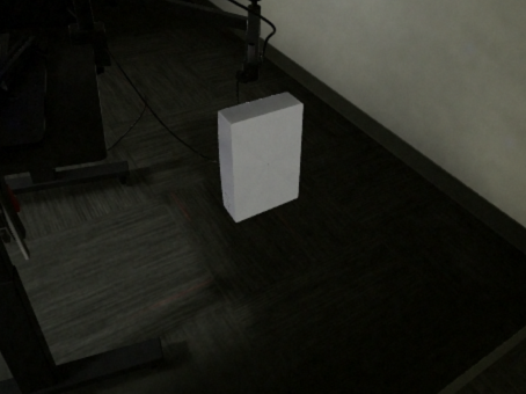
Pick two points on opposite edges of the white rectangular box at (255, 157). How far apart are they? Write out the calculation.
True size ≈ 7.9 cm
Endpoints: (219, 159), (299, 155)
Apparent size = √((299 − 219)² + (159 − 155)²) = 80 px
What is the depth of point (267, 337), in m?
1.52
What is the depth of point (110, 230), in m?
1.83
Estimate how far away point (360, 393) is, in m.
1.40
